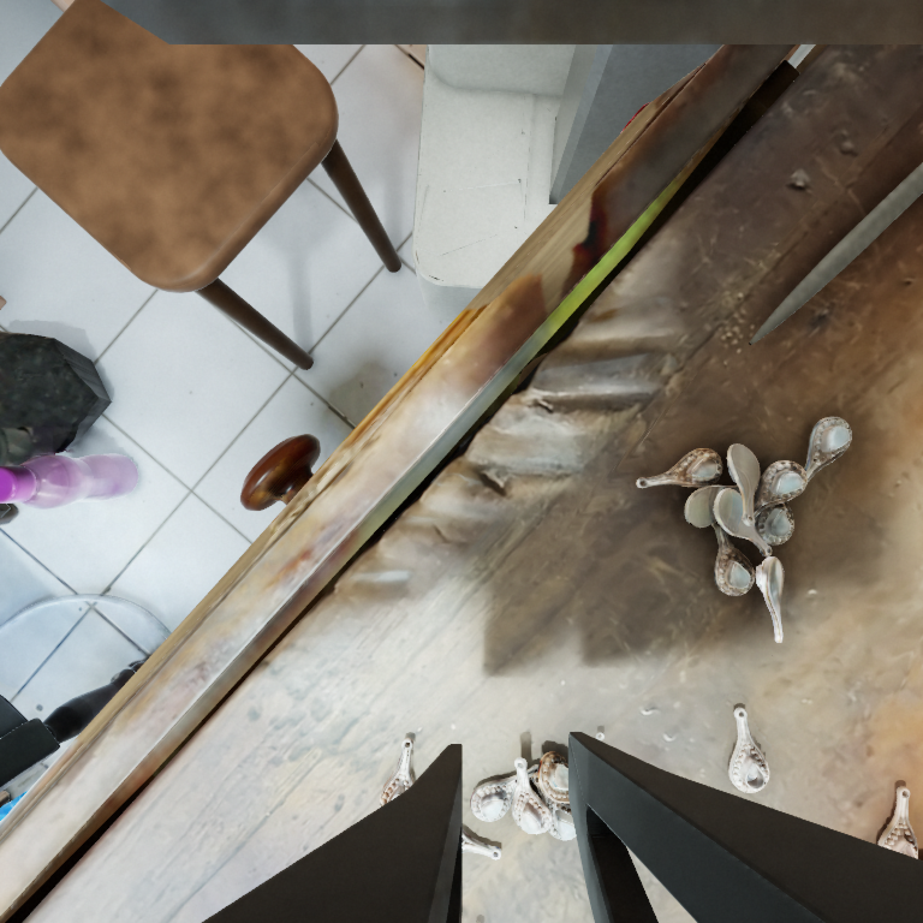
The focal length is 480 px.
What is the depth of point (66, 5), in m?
0.814
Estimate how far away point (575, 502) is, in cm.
13.2
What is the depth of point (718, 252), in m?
0.131
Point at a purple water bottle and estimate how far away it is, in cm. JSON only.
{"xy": [85, 476], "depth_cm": 80.8}
